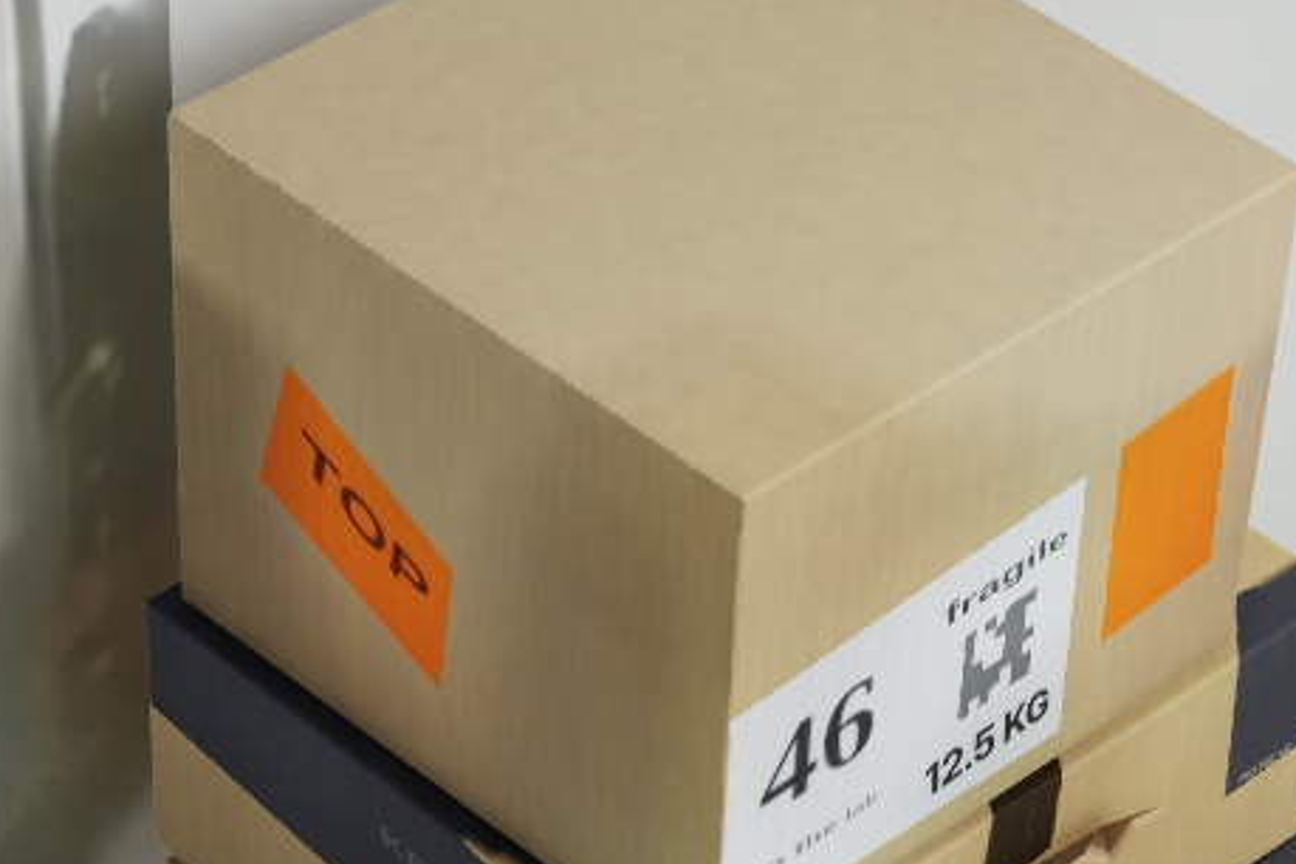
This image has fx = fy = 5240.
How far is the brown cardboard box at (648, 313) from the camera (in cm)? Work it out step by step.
Real span: about 33.5 cm
Edge pixels: (291, 51), (1157, 688)
Span in the image = sqrt((1157 - 291)^2 + (688 - 51)^2) = 1075 px
Distance from the camera = focal length * real span / span in the image = 5240 * 33.5 / 1075 = 163.3 cm
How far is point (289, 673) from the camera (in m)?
1.646
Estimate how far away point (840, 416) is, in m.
1.462
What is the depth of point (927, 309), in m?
1.500
